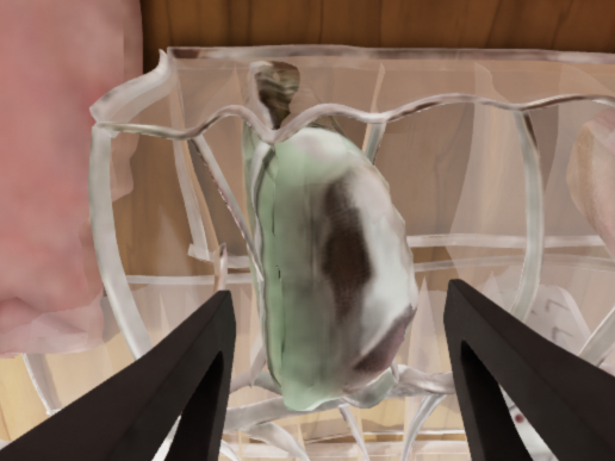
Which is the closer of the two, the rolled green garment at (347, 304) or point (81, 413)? point (81, 413)
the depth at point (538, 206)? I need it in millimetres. 114 mm
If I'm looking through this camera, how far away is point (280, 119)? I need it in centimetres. 11.3 cm
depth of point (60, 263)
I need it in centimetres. 20.2 cm
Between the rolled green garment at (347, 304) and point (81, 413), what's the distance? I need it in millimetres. 63 mm
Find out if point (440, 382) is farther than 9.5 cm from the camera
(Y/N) Y
